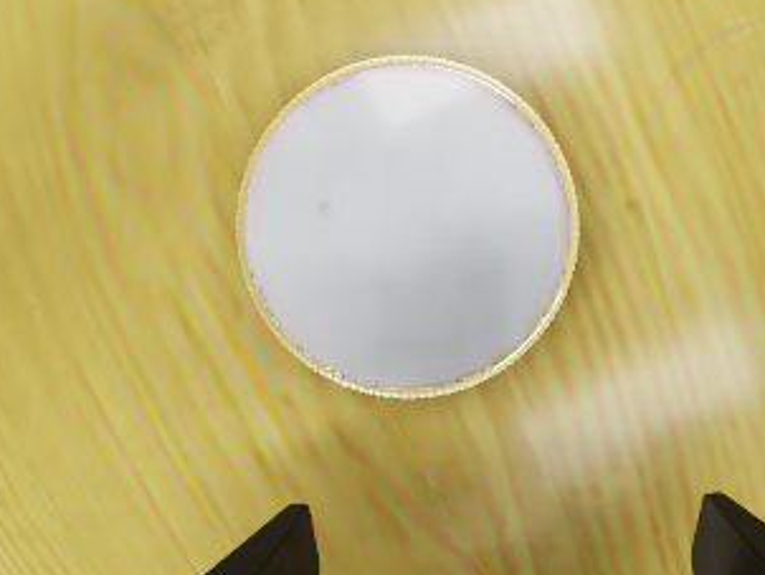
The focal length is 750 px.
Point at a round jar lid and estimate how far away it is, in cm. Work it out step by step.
Location: (396, 246)
Opposite edges: (407, 55), (407, 397)
Span in the image = 397 - 55 = 342 px
Physical span ~ 8.7 cm
Depth = focal length * physical span / span in the image = 750 * 8.7 / 342 = 19.1 cm
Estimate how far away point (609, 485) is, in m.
0.210
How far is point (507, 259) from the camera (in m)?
0.187
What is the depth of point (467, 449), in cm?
20.7
